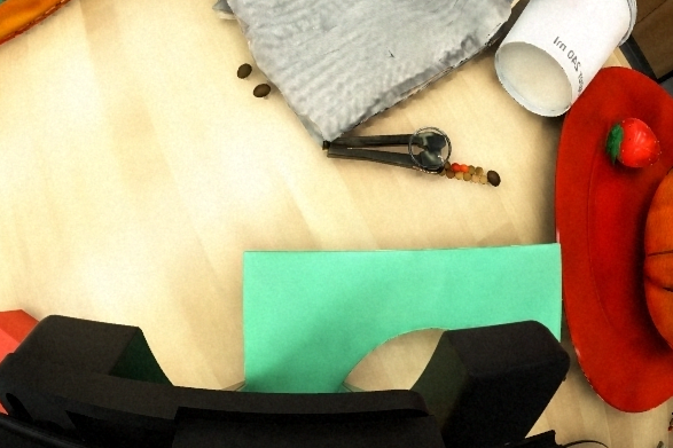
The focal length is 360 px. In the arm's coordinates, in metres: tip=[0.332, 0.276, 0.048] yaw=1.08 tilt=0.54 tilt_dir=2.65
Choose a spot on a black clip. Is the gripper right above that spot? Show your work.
Black clip: at (433, 155)
Spot straight below the gripper: (291, 375)
Error right in the image: about 0.074 m
Error up in the image: about 0.114 m
Image right, in the arm's axes = (cos(yaw), sin(yaw)) = (cos(1.08), sin(1.08)) = (0.471, 0.882)
Image up, in the arm's axes = (-sin(yaw), cos(yaw)) = (-0.882, 0.471)
Move = error right * image right + error up * image up = 0.074 * (0.471, 0.882) + 0.114 * (-0.882, 0.471) = (-0.066, 0.119) m
Goal = tip + move = (0.332, 0.276) + (-0.066, 0.119) = (0.266, 0.395) m
Length of the move = sqrt((-0.066)^2 + 0.119^2) = 0.136 m
Lined up (within 0.02 m)? 0.136 >= 0.02, so no
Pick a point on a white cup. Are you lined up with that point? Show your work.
White cup: at (533, 72)
Spot straight below the gripper: (291, 375)
Error right in the image: about 0.137 m
Error up in the image: about 0.163 m
Image right, in the arm's axes = (cos(yaw), sin(yaw)) = (cos(1.08), sin(1.08)) = (0.471, 0.882)
Image up, in the arm's axes = (-sin(yaw), cos(yaw)) = (-0.882, 0.471)
Move = error right * image right + error up * image up = 0.137 * (0.471, 0.882) + 0.163 * (-0.882, 0.471) = (-0.079, 0.198) m
Goal = tip + move = (0.332, 0.276) + (-0.079, 0.198) = (0.253, 0.474) m
Length of the move = sqrt((-0.079)^2 + 0.198^2) = 0.213 m
Lined up (within 0.02 m)? 0.213 >= 0.02, so no
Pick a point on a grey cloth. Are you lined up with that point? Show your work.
Grey cloth: at (429, 13)
Spot straight below the gripper: (291, 375)
Error right in the image: about 0.079 m
Error up in the image: about 0.203 m
Image right, in the arm's axes = (cos(yaw), sin(yaw)) = (cos(1.08), sin(1.08)) = (0.471, 0.882)
Image up, in the arm's axes = (-sin(yaw), cos(yaw)) = (-0.882, 0.471)
Move = error right * image right + error up * image up = 0.079 * (0.471, 0.882) + 0.203 * (-0.882, 0.471) = (-0.142, 0.165) m
Goal = tip + move = (0.332, 0.276) + (-0.142, 0.165) = (0.190, 0.441) m
Length of the move = sqrt((-0.142)^2 + 0.165^2) = 0.218 m
Lined up (within 0.02 m)? 0.218 >= 0.02, so no
